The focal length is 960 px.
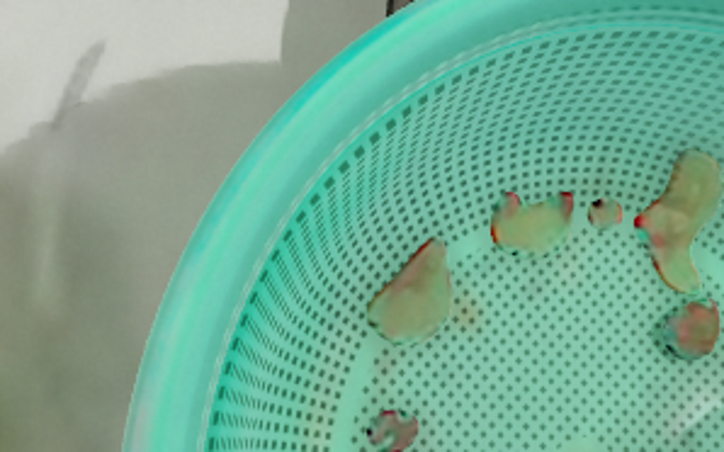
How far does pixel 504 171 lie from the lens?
1.054 feet

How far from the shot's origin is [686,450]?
0.336m

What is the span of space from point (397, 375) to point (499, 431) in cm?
4.1

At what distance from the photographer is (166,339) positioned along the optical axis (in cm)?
20.7

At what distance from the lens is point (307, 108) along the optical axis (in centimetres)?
22.3

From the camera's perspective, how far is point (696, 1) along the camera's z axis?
264 mm

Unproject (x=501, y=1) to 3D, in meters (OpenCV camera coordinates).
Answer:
(0.036, -0.057, 0.240)

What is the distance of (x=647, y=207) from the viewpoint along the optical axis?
0.338m

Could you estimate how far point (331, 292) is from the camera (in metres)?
0.298

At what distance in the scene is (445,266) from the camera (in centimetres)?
31.8

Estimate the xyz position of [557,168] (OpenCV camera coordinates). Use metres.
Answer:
(0.068, -0.020, 0.328)

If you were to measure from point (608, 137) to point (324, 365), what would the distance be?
0.405ft

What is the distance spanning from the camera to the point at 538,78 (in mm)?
287

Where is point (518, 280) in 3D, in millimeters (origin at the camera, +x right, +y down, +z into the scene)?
(54, 19, 329)
